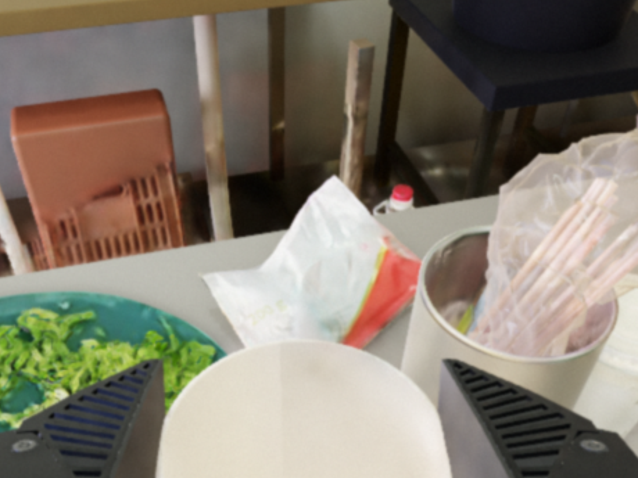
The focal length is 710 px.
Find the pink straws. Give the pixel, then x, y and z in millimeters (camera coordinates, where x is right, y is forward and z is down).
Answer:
[567, 244], at (114, 336, 4)

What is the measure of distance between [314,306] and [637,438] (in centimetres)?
24.2

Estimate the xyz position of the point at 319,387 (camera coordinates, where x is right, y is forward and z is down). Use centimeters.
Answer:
(0.0, 22.4, 4.8)

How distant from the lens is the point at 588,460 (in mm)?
144

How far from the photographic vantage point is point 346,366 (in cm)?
21.7

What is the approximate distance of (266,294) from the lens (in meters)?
0.526

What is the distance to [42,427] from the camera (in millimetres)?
151

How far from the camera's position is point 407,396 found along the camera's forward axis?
0.206 m

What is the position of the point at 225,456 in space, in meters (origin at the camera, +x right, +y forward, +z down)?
(-0.031, 0.225, 0.072)

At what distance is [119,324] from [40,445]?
0.408 meters

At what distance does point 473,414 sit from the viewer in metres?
0.163

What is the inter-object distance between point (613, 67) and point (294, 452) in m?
1.333

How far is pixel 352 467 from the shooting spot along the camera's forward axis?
0.776ft

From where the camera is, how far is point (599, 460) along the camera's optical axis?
0.144 metres
